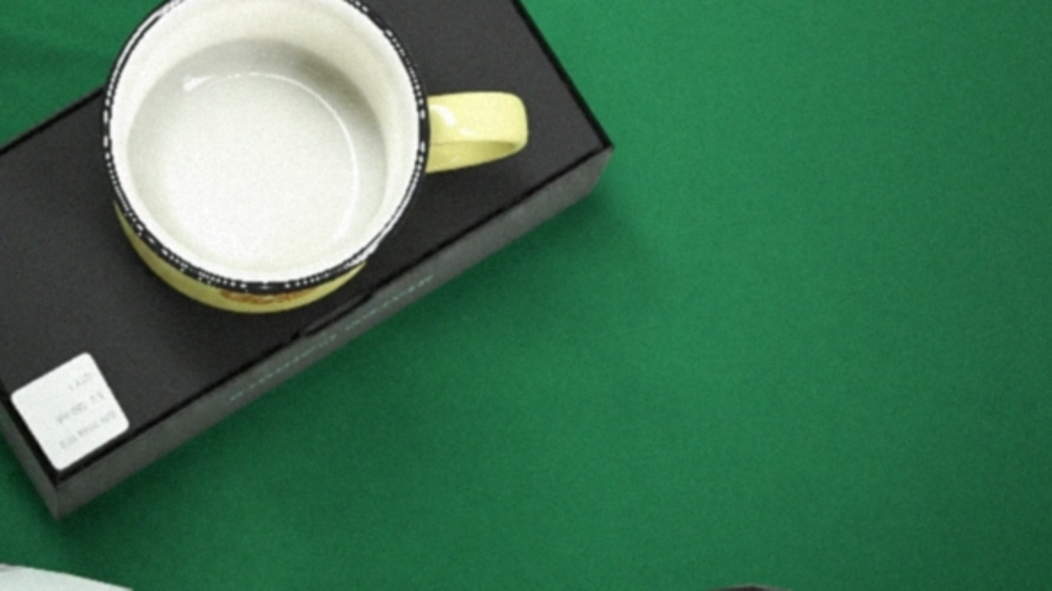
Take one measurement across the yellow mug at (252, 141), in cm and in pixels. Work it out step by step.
True size ≈ 9.7 cm
Endpoints: (128, 236), (396, 33)
Size in pixels = √((396 - 128)² + (236 - 33)²) = 336 px
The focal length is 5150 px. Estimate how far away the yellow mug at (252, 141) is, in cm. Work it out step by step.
Depth = focal length × true size / size in pixels = 5150 × 9.7 / 336 = 148.7 cm
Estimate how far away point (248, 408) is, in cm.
162.8
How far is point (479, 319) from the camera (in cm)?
163.8
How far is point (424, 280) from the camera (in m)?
1.601
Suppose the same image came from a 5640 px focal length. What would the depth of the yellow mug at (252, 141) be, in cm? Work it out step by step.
Depth = focal length × true size / size in pixels = 5640 × 9.7 / 336 = 162.8 cm
